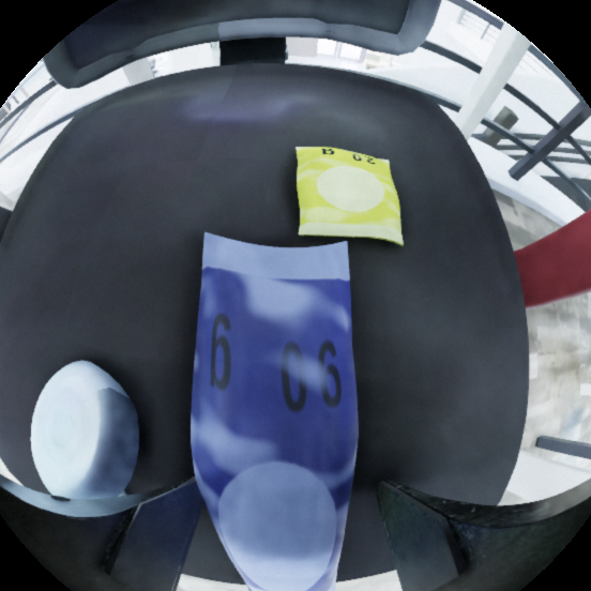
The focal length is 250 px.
How far is the blue packet at <288, 539> from me, looking through this camera?
Answer: 6.2 cm.
Say the depth of the small yellow packet at <360, 180>.
Answer: 12.9 cm.
Let me know whether the surface at <305, 379> is farther from the camera than 3.4 cm.
Answer: Yes.
closer one? the surface at <474, 237> / the surface at <169, 333>
Answer: The surface at <169, 333>.
What's the camera's distance to the surface at <258, 288>?
Answer: 8.7 cm.
Camera distance of the surface at <133, 292>?
Answer: 11.6 cm.
Estimate how far from the lens the surface at <466, 266> is.
Answer: 13.6 cm.
In this photo, does the surface at <97, 233> lie less than 8 cm from the point the shot was taken from?
Answer: No.
